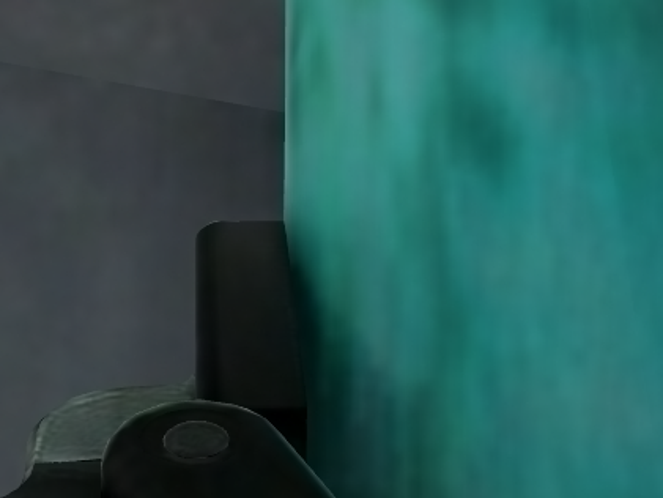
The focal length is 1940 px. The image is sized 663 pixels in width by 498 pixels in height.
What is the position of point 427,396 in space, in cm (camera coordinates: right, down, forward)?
(0.7, 1.0, 14.1)

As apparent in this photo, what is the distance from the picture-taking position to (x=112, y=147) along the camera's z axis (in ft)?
1.654

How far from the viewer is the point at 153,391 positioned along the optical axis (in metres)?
0.140

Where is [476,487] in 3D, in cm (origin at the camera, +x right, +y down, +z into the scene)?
(1.0, 1.6, 13.7)

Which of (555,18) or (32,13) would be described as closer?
(555,18)

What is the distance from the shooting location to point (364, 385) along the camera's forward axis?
0.474ft

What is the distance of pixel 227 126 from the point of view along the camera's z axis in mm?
523

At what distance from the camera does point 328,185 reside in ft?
0.503

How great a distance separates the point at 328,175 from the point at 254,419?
3.3 cm

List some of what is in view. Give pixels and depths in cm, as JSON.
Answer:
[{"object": "teal cup", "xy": [566, 100], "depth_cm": 14.6}]

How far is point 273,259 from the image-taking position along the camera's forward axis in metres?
0.156

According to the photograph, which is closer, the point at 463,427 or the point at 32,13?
the point at 463,427

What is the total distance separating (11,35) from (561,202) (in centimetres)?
35.2

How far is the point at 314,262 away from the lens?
0.502ft

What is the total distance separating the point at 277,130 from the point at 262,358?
394 millimetres

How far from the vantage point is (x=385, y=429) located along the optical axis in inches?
5.59

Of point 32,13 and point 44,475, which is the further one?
point 32,13

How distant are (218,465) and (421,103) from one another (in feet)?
0.130
